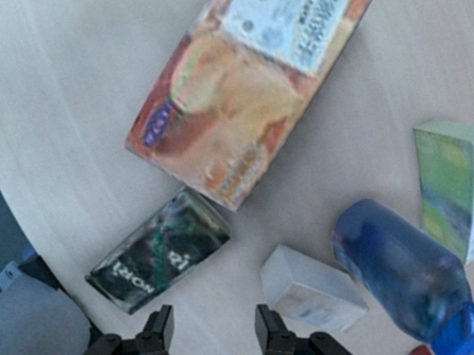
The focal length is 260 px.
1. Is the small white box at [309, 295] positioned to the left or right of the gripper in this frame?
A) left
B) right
B
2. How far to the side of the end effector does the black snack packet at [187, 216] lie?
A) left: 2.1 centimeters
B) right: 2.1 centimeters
A
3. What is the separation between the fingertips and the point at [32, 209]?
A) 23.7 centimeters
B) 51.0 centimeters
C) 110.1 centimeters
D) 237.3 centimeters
A
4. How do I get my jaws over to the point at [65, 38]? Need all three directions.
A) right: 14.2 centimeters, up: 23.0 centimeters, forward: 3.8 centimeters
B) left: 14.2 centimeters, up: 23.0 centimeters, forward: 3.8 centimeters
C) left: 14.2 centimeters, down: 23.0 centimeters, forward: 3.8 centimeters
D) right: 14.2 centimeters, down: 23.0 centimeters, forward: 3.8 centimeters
B
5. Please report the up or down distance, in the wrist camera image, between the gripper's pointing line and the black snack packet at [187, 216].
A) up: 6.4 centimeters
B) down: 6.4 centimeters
A
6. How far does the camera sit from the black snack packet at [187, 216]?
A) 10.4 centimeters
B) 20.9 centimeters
B
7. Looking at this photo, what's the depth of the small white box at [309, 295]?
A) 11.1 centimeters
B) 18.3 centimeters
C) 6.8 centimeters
B
